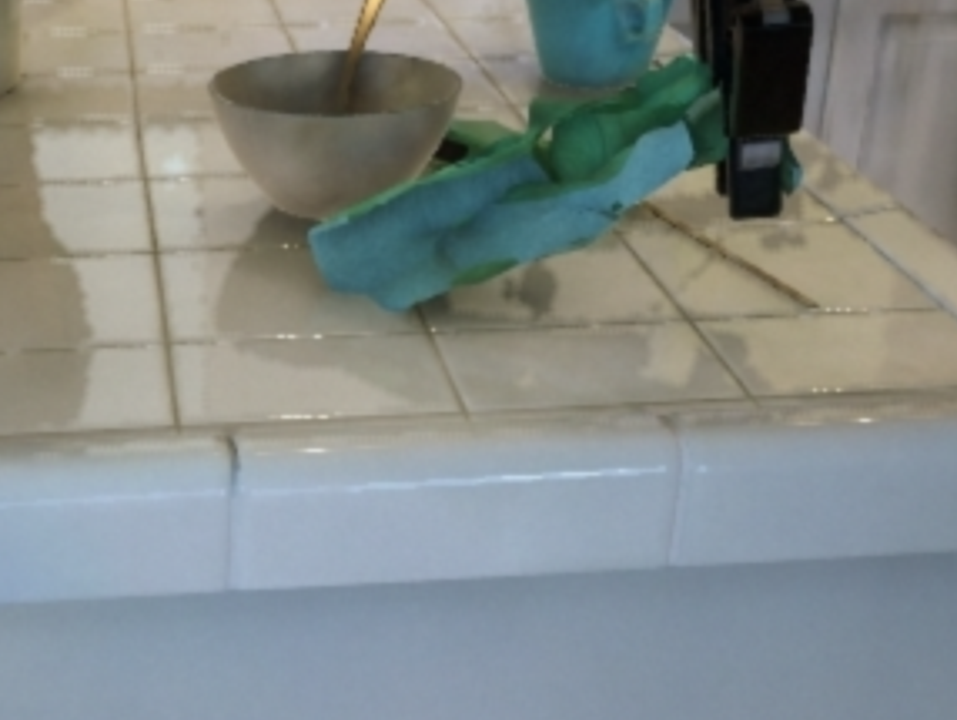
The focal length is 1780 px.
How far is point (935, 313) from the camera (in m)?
0.760
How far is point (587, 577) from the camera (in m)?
0.688
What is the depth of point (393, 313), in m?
0.767
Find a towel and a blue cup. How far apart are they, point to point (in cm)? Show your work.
Towel: pixel (557, 182), depth ~ 79.4 cm
Blue cup: pixel (624, 1), depth ~ 104.4 cm
Difference in the image plane ~ 16.3 cm
Depth difference = 104.4 - 79.4 = 25.0 cm
Straight-line distance = sqrt(difference in the image plane**2 + depth difference**2) = sqrt(16.3**2 + 25.0**2) = 29.8 cm
